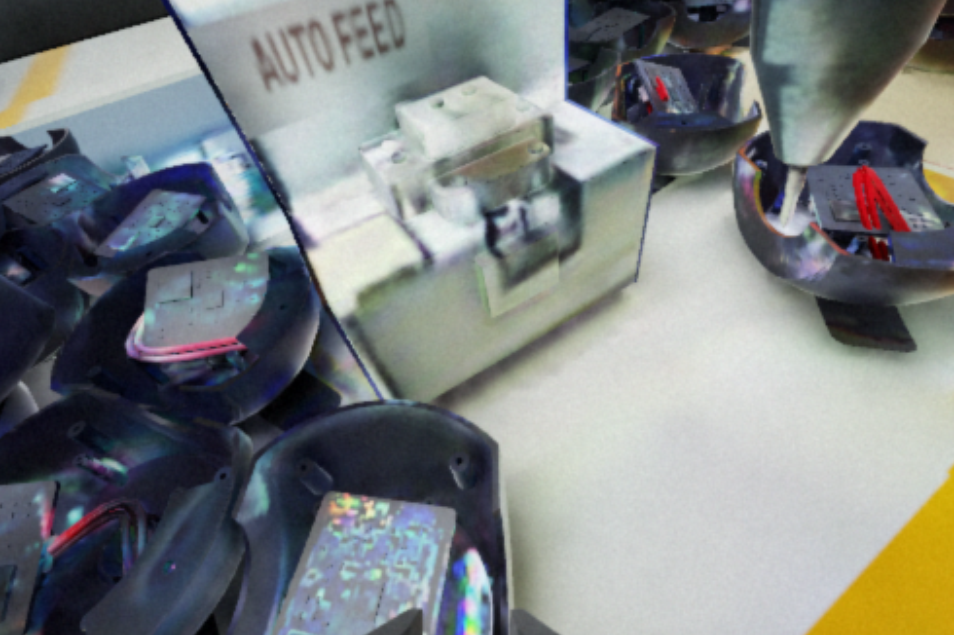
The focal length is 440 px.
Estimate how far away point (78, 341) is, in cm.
18.6
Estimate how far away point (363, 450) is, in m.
0.151
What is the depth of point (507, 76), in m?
0.166
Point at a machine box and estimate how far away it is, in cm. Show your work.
Position in the image: (427, 90)
Edge pixels: (268, 187), (568, 28)
Apparent size = sqrt((568 - 268)^2 + (187 - 28)^2) = 340 px
Physical size: about 12.4 cm
Depth = focal length * physical size / apparent size = 440 * 12.4 / 340 = 16.0 cm
